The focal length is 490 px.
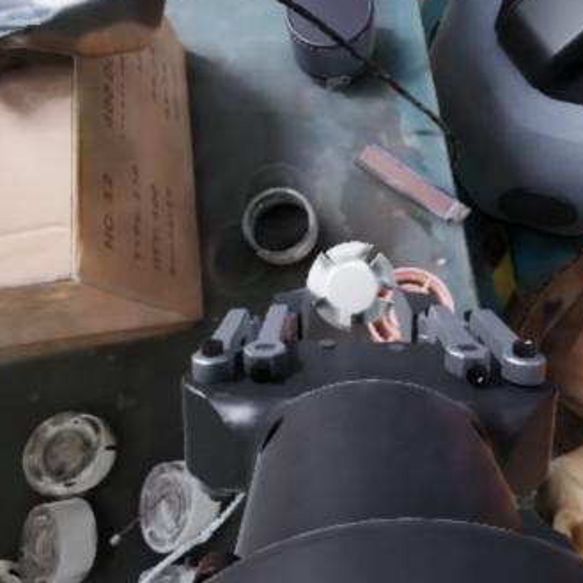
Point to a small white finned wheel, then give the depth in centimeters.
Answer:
(346,296), 23.0 centimeters

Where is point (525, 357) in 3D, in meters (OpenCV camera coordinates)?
(0.057, 0.015, 0.116)

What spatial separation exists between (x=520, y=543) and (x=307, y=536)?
0.02 metres

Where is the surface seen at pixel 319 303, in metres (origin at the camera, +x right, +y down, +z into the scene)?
(0.015, 0.004, 0.241)

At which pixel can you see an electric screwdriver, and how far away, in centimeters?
[57, 9], 20.7 centimeters

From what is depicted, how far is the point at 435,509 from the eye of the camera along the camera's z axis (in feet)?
0.21

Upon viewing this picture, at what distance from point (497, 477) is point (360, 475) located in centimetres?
2.5

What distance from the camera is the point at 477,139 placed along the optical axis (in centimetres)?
81.8

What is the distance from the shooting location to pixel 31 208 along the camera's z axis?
0.755 feet

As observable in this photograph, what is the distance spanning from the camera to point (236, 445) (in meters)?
0.11

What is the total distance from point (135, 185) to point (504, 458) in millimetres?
258

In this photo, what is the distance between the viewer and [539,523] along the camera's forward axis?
0.233ft

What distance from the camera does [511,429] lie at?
0.11m

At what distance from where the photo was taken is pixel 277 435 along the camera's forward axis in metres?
0.10

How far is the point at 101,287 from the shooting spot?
248 mm
